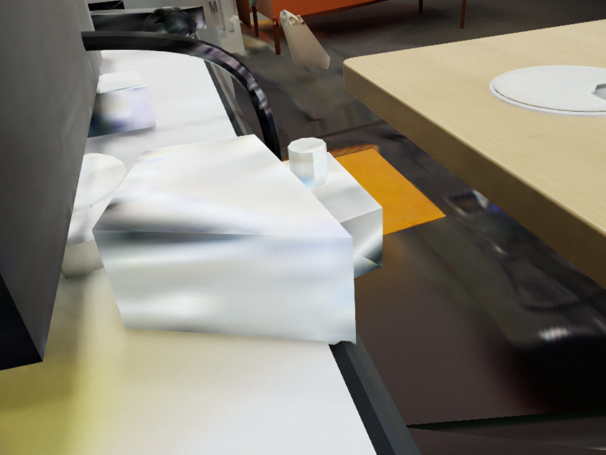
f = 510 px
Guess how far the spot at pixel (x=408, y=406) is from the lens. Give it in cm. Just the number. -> 105.4
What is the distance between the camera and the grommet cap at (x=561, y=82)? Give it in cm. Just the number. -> 31.1
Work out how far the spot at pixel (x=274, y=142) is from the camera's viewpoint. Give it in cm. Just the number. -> 19.8
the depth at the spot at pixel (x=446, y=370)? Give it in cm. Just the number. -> 112.6
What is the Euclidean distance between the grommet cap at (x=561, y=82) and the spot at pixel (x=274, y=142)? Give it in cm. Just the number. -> 21.1
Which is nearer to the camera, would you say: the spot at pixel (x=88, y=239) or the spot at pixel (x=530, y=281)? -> spot at pixel (x=88, y=239)
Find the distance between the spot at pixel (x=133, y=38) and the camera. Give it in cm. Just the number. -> 16.0
